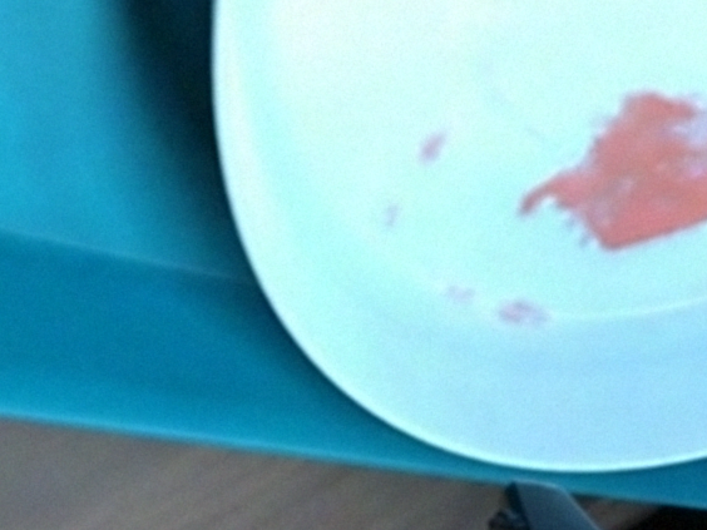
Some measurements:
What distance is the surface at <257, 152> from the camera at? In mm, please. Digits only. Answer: 199
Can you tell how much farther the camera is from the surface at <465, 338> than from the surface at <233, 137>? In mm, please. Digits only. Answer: 64
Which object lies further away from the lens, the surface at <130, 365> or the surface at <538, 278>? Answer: surface at <538, 278>
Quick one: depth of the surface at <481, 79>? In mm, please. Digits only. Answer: 215
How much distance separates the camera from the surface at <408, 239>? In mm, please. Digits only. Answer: 228
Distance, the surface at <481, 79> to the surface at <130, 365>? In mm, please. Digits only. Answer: 58
